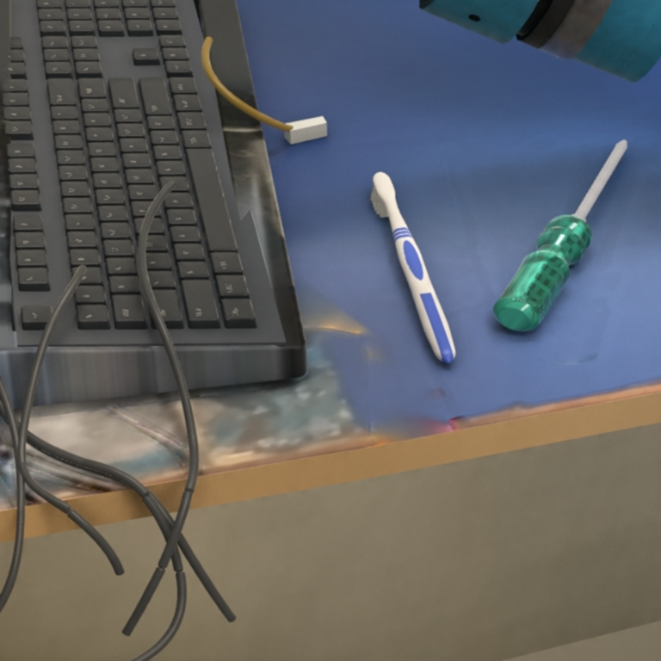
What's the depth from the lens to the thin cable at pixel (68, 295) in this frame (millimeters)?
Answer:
1102
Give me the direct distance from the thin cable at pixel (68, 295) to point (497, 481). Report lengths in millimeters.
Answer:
1015
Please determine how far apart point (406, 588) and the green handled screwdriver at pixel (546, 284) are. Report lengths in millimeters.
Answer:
978
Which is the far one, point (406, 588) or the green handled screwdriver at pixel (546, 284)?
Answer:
point (406, 588)
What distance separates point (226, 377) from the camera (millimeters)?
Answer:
1116
